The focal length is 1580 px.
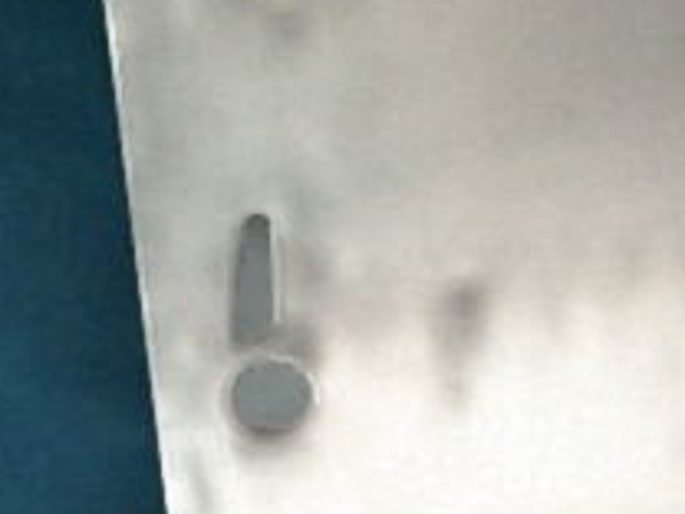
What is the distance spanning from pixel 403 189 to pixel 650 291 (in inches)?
0.85

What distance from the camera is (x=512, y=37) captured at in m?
0.113

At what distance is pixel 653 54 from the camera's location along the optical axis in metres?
0.114

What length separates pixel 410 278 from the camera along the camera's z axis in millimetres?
122

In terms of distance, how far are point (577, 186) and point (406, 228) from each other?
13mm

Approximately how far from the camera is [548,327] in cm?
12.4

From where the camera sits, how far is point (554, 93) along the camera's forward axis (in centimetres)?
11.5

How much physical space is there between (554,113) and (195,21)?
0.087 feet

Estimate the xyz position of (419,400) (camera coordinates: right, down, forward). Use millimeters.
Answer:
(6, 12, 127)

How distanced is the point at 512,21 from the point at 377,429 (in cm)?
3.6

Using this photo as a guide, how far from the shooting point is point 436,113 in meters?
0.115

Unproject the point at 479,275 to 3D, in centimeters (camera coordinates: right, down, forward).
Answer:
(1.1, 0.1, 12.2)

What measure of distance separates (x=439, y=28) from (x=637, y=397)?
3.6 cm

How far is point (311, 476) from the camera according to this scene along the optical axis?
13.0 centimetres

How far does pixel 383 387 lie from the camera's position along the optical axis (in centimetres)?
12.6

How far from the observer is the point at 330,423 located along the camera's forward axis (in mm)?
127

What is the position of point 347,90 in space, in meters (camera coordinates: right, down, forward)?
(0.000, -0.012, 0.114)

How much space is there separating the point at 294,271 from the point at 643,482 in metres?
0.036
